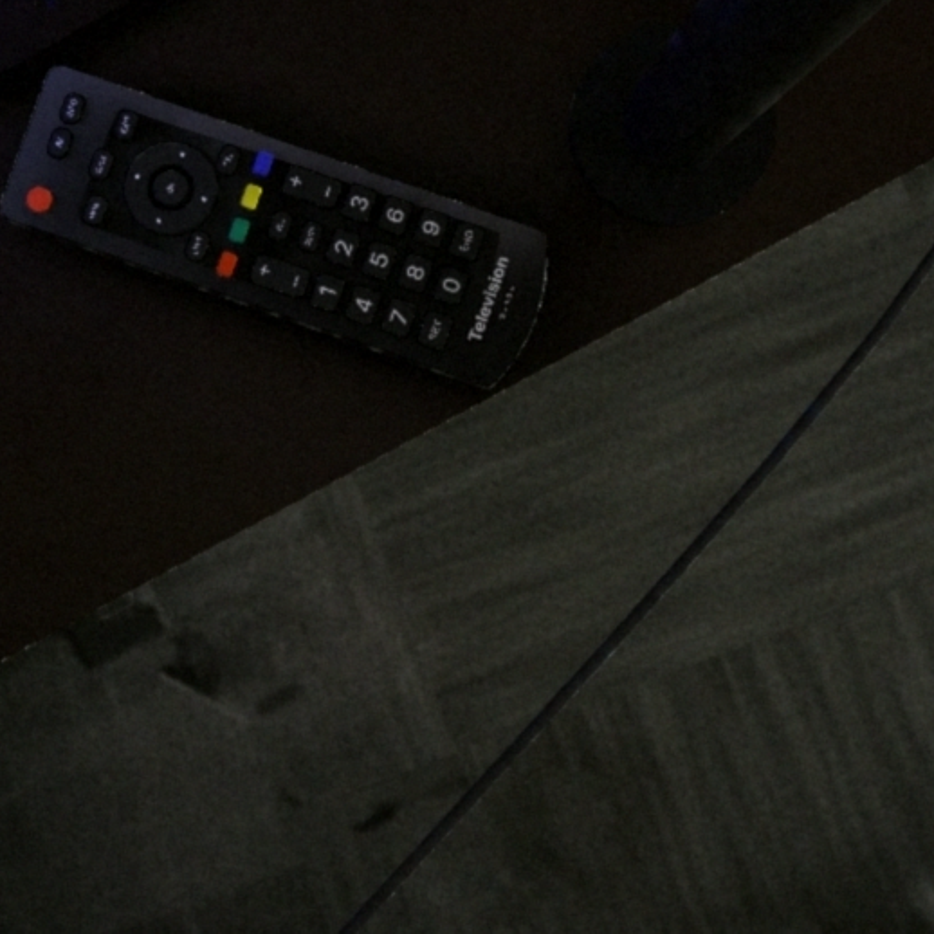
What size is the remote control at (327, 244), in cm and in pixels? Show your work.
True span ≈ 16.1 cm
Edges: (23, 138), (535, 317)
Span in the image = sqrt((535 - 23)^2 + (317 - 138)^2) = 542 px
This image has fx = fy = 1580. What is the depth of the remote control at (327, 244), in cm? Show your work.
Distance = focal length * true span / span in the image = 1580 * 16.1 / 542 = 46.9 cm
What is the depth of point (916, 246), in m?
1.278
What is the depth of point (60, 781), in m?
1.282
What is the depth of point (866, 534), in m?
1.268
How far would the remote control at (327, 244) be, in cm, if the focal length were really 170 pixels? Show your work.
Distance = focal length * true span / span in the image = 170 * 16.1 / 542 = 5.0 cm
